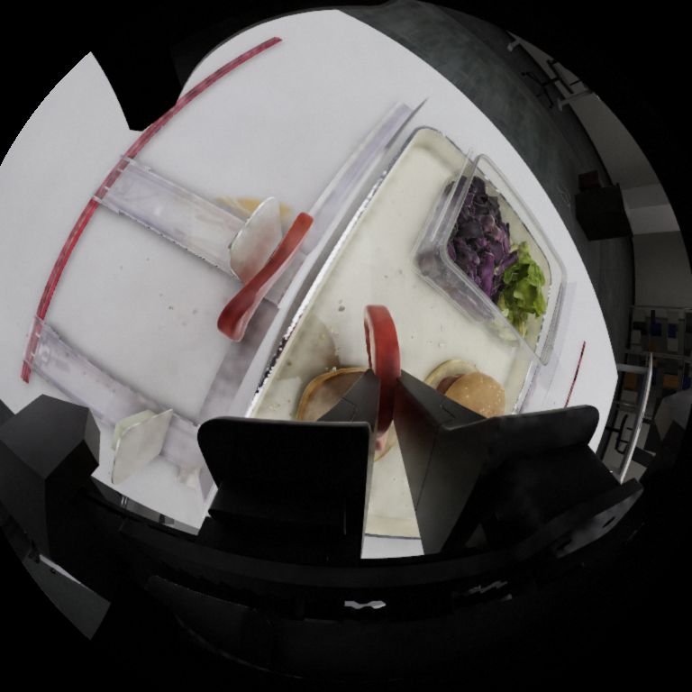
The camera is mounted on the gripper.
Comparing the clear plastic holder located at <92, 384> with the spot at pixel <409, 298>, the nearer to the camera is the clear plastic holder located at <92, 384>.
From where the picture was taken, the purple cabbage located at <468, 258> is about 20.0 centimetres away.
The depth of the red tomato slice located at <385, 330> is 10.3 centimetres.
